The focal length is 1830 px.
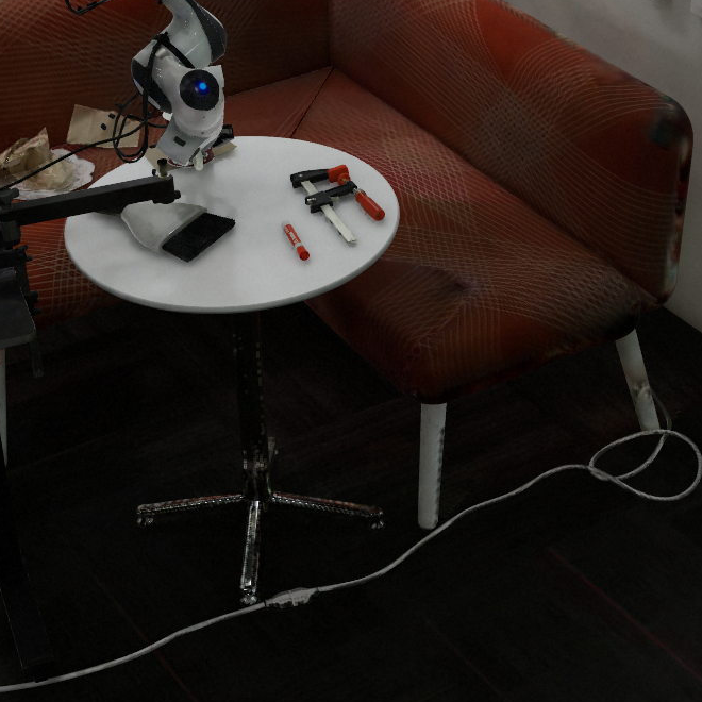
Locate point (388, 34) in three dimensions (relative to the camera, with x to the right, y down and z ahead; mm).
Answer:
(87, -726, 4191)

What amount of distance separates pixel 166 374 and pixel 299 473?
1.620ft

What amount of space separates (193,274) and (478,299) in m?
0.649

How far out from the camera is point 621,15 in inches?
156.51

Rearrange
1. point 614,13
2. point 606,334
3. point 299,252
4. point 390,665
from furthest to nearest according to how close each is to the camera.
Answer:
1. point 614,13
2. point 606,334
3. point 390,665
4. point 299,252

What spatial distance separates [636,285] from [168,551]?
1079mm

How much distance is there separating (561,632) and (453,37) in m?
1.314

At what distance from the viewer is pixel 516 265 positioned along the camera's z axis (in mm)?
3656

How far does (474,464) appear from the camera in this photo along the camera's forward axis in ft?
12.773

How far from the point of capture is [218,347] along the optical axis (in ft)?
14.093

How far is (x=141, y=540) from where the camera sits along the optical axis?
3.718 metres

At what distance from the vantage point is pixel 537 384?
4.130m

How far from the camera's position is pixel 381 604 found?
3536 millimetres

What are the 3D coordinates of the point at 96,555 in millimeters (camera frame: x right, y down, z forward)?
(-509, 409, 3684)

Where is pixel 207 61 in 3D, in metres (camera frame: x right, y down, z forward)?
(-0.248, -0.502, 3.169)

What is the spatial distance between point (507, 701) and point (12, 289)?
114.5cm

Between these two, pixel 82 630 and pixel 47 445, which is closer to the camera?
pixel 82 630

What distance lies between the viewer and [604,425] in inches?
157.16

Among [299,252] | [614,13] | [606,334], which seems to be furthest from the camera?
[614,13]

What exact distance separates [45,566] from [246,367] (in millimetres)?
591

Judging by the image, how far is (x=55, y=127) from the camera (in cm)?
417.9

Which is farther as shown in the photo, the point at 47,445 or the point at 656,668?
the point at 47,445

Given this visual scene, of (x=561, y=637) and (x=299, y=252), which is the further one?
(x=561, y=637)
